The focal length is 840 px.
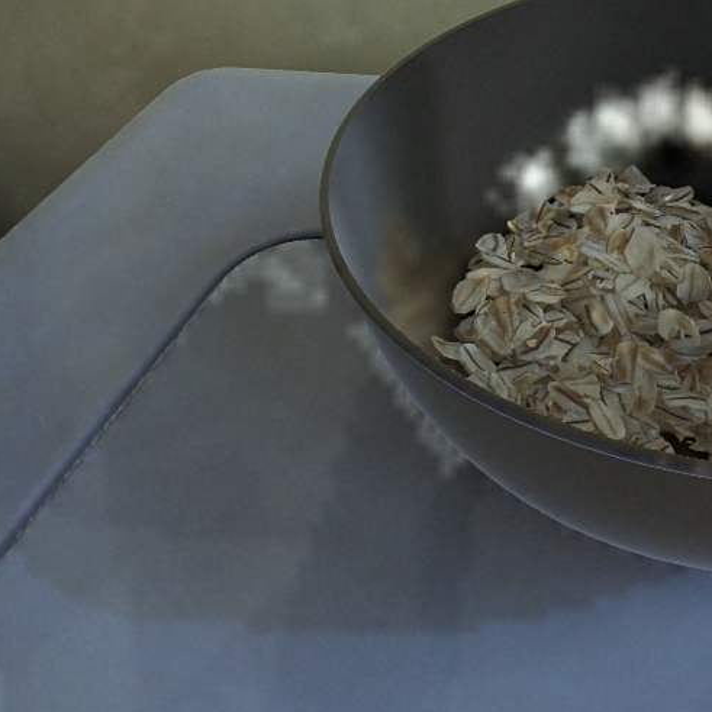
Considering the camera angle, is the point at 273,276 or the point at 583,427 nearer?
the point at 583,427

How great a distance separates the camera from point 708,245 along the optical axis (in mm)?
161

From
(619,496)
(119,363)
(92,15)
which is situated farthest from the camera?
(92,15)

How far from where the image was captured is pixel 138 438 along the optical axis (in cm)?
18.1

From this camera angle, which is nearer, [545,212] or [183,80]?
[545,212]

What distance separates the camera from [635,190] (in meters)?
0.168

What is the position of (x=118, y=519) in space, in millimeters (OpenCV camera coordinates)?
(-46, 32, 167)

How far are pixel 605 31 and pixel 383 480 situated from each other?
0.327ft

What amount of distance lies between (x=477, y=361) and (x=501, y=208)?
0.040 m

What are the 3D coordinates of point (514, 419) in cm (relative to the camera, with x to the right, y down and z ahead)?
(1.7, 0.7, 8.9)

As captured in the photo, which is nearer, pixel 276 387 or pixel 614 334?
pixel 614 334

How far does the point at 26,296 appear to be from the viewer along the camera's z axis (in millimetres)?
225

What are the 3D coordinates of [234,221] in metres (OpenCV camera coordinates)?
(-0.034, -0.037, 0.233)

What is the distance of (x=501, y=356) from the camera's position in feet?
0.492

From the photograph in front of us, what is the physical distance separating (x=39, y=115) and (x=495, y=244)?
376mm

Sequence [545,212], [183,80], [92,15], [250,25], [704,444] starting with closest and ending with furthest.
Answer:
[704,444], [545,212], [183,80], [250,25], [92,15]

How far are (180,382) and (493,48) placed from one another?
0.098m

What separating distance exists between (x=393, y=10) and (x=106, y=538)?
244 millimetres

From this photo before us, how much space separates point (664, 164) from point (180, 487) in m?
0.121

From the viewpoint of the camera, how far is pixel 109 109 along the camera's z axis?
43.6cm

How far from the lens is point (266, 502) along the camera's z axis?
164mm

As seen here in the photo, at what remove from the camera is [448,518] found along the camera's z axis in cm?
15.4

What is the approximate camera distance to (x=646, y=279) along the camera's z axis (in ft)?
0.508
